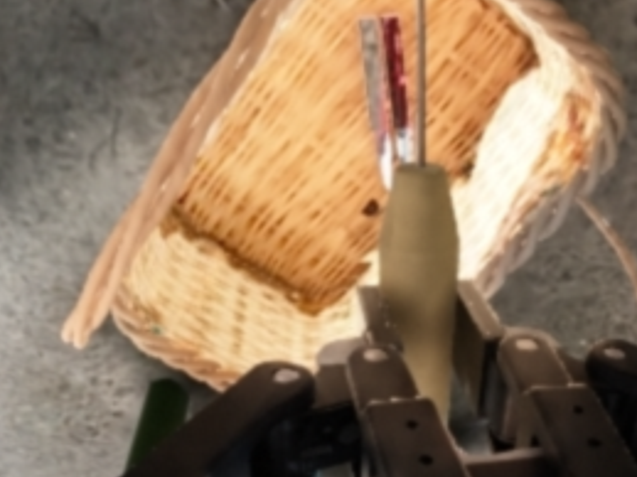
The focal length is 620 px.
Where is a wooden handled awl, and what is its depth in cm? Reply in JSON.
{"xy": [424, 303], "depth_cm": 15.2}
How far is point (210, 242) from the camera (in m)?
0.39
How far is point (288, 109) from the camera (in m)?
0.34
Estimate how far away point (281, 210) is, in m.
0.37
